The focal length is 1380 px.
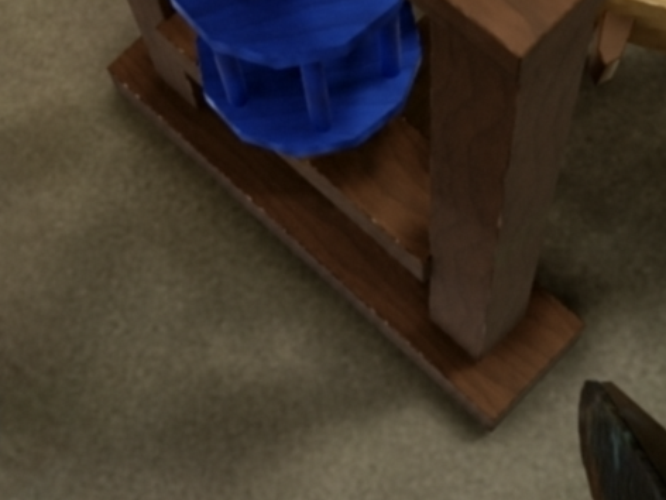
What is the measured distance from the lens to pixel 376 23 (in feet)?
0.846

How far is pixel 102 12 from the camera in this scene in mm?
430

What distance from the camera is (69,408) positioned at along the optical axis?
39.0 centimetres

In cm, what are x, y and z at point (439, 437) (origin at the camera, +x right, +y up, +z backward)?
(2.9, -5.1, -38.1)

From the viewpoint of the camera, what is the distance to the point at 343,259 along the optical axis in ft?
1.251

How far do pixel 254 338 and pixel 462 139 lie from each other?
160mm

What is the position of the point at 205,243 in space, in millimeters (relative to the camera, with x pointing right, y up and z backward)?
(-37, 2, -403)

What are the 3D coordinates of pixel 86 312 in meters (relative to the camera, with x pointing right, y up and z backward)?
(-0.071, -0.018, -0.398)

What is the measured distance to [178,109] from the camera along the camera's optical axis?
39.9cm

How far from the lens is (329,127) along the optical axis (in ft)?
0.975

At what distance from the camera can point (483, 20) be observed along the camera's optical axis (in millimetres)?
181

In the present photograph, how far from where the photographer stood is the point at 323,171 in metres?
0.331

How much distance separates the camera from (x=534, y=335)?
37.1 cm
